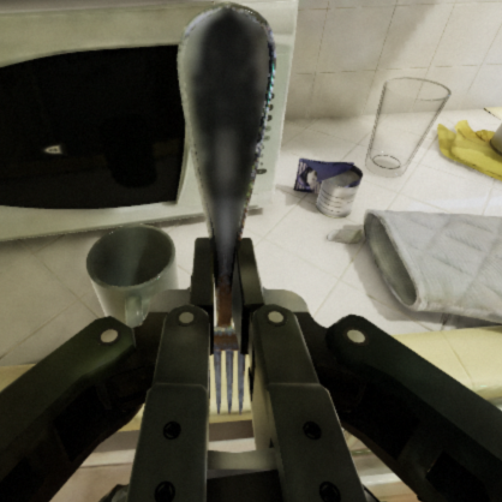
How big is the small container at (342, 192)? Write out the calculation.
Actual span ≈ 9.4 cm
Opposite edges: (295, 180), (356, 192)
Span in pixels = √((356 − 295)² + (192 − 180)²) = 62 px
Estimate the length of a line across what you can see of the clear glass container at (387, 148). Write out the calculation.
Actual span ≈ 8.1 cm
Opposite edges: (377, 110), (425, 138)
Span in pixels = √((425 − 377)² + (138 − 110)²) = 56 px
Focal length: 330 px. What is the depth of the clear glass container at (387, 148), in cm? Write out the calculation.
Depth = focal length × actual span ÷ span in pixels = 330 × 8.1 ÷ 56 = 47.7 cm
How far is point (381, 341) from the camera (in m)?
0.078
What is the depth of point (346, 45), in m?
0.623
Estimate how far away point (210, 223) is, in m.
0.109
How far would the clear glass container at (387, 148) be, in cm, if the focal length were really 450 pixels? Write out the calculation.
Depth = focal length × actual span ÷ span in pixels = 450 × 8.1 ÷ 56 = 65.1 cm
